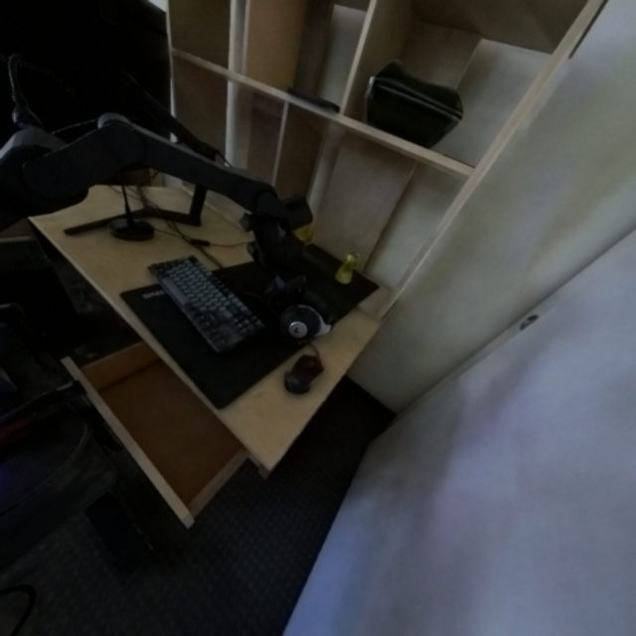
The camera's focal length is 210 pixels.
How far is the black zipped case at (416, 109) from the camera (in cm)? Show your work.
True span ≈ 23.2 cm
Opposite edges: (368, 85), (454, 128)
Span in pixels = sqrt((454 - 368)^2 + (128 - 85)^2) = 96 px
Depth = focal length * true span / span in pixels = 210 * 23.2 / 96 = 50.8 cm
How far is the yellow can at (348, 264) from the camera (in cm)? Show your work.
True span ≈ 13.1 cm
Opposite edges: (340, 283), (355, 252)
Span in pixels = sqrt((355 - 340)^2 + (283 - 252)^2) = 34 px
Depth = focal length * true span / span in pixels = 210 * 13.1 / 34 = 80.9 cm
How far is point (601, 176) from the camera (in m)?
0.571
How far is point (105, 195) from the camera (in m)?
0.833
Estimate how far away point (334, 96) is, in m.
0.820
